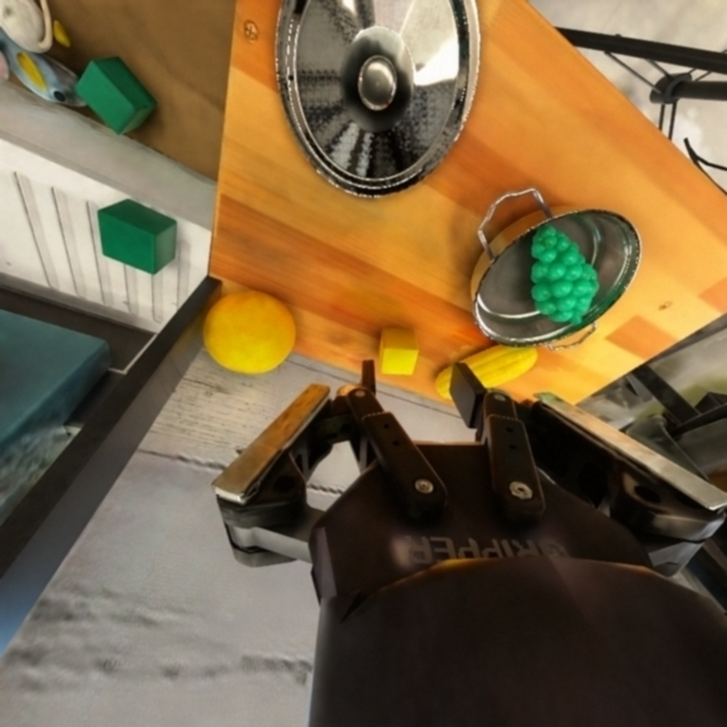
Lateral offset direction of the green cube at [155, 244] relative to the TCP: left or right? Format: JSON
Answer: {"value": "left"}
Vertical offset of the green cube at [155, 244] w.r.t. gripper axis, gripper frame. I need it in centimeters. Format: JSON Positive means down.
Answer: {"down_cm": -7.1}
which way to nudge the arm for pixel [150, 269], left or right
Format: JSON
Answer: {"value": "left"}
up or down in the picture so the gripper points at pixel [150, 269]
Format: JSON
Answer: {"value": "up"}
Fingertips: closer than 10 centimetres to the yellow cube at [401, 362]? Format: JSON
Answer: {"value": true}
